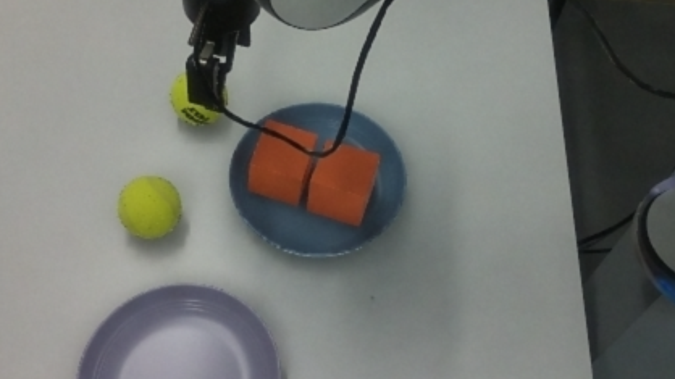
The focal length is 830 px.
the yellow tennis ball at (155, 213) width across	0.07m
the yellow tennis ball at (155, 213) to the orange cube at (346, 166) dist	0.21m
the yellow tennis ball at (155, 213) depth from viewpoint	0.86m
